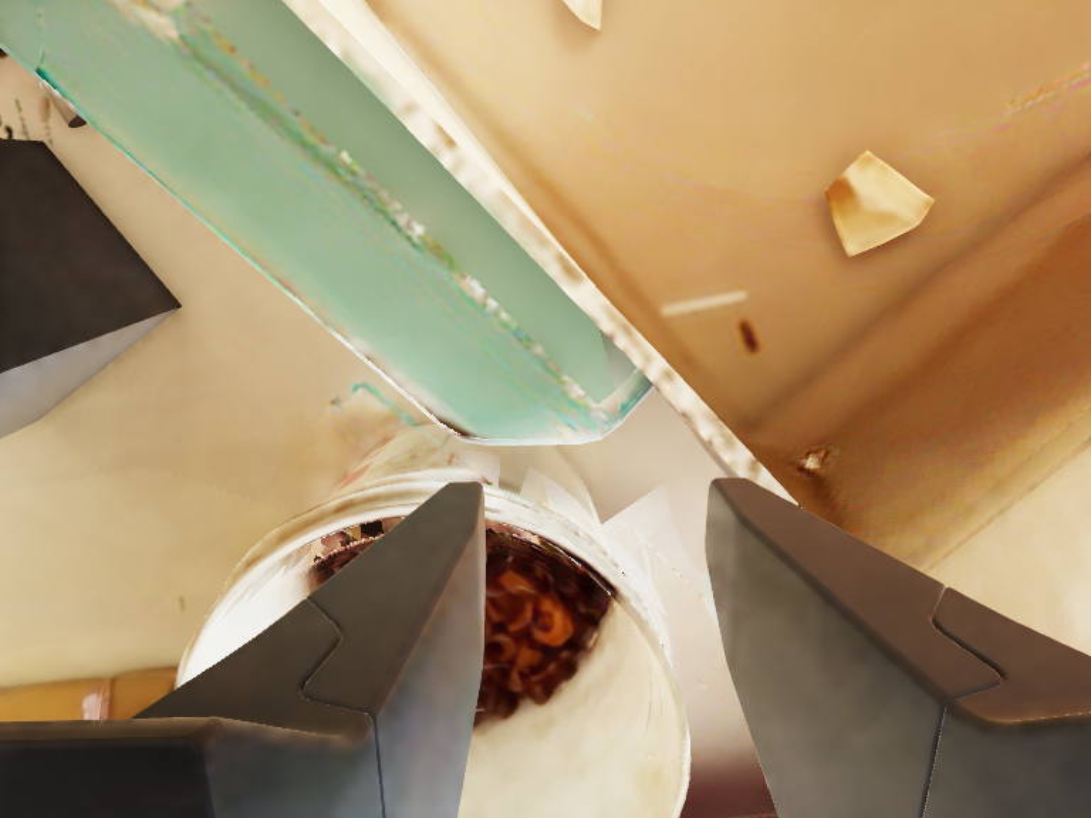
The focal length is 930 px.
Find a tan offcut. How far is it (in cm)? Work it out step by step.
Pixel: (862, 219)
Opposite edges: (839, 239), (902, 176)
Size in the image = √((902 − 839)² + (239 − 176)²) = 89 px
True size ≈ 1.7 cm
Distance from the camera = focal length × true size / size in the image = 930 × 1.7 / 89 = 17.8 cm
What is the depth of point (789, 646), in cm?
8.3
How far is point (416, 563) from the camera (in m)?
0.08
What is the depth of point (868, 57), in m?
0.19
